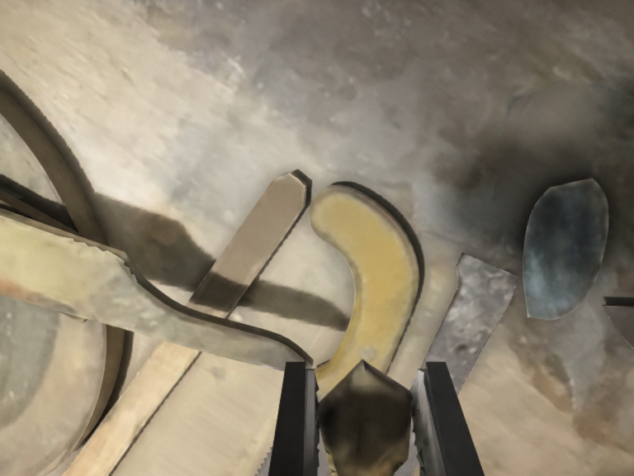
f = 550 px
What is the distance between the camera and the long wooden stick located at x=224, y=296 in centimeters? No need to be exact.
38

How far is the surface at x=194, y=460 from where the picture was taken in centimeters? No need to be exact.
42

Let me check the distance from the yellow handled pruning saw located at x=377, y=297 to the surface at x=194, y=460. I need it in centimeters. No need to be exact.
20

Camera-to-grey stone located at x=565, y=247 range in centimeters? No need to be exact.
35

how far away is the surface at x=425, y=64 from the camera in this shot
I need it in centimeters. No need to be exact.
36

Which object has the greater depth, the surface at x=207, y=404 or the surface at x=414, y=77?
surface at x=207, y=404

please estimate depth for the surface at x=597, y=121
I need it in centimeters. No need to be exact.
36

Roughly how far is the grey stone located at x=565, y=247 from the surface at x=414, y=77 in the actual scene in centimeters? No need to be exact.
15

